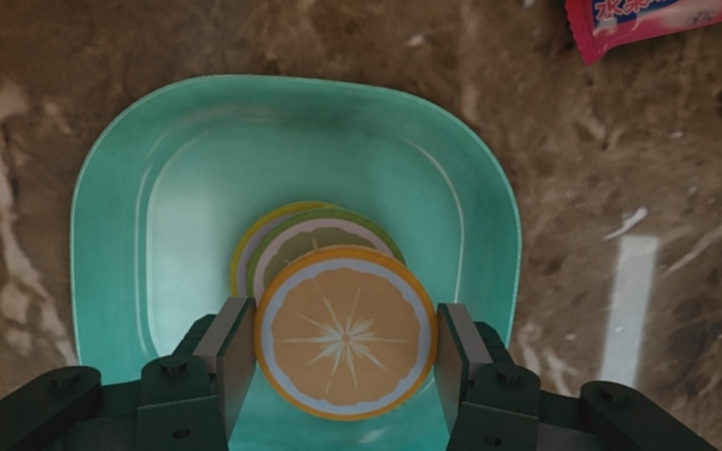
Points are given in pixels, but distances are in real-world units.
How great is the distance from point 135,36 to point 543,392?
0.500 ft

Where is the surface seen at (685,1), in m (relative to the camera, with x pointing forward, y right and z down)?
(0.159, 0.091, -0.063)

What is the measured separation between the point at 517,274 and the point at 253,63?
103 millimetres

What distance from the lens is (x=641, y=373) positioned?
0.203 meters

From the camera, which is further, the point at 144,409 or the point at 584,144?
the point at 584,144

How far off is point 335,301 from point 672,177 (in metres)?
0.120

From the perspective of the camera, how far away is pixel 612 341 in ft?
0.656

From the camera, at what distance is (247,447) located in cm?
19.9

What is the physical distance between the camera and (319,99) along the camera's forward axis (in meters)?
0.170

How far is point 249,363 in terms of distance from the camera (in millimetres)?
146

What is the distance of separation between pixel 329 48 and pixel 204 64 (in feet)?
0.128

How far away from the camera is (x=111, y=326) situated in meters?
0.186

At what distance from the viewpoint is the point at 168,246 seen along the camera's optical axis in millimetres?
187

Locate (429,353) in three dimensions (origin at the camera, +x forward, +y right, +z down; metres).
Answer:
(0.153, 0.019, 0.035)

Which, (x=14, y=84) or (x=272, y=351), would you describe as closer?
(x=272, y=351)

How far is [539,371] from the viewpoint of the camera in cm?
20.3

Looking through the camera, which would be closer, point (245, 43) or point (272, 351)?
point (272, 351)
